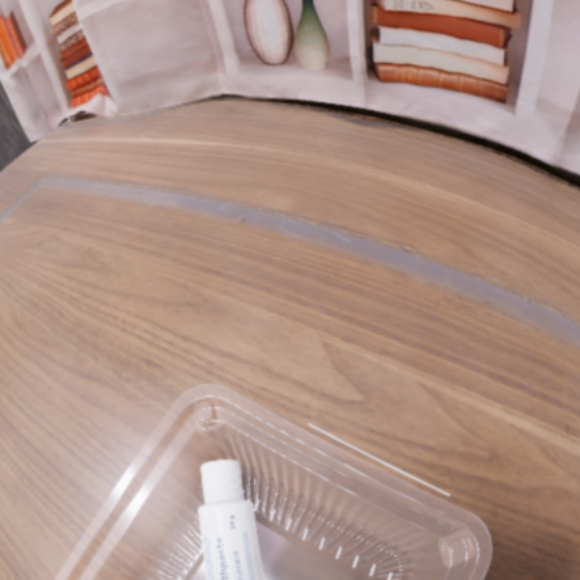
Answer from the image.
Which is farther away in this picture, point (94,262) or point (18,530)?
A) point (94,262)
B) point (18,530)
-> A) point (94,262)
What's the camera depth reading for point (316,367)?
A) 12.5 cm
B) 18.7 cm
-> B) 18.7 cm
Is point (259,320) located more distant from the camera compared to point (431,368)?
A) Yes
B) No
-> A) Yes
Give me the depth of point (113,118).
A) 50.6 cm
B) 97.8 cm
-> A) 50.6 cm
